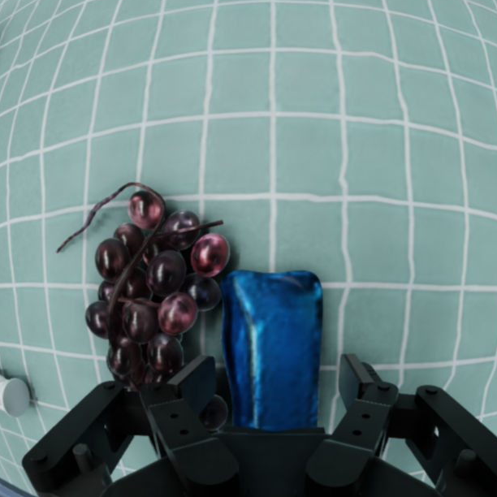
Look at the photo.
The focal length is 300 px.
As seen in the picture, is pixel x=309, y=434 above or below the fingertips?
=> below
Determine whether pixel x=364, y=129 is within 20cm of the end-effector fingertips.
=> yes
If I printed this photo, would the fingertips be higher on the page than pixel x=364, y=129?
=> no
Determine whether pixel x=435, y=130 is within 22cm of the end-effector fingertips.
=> yes
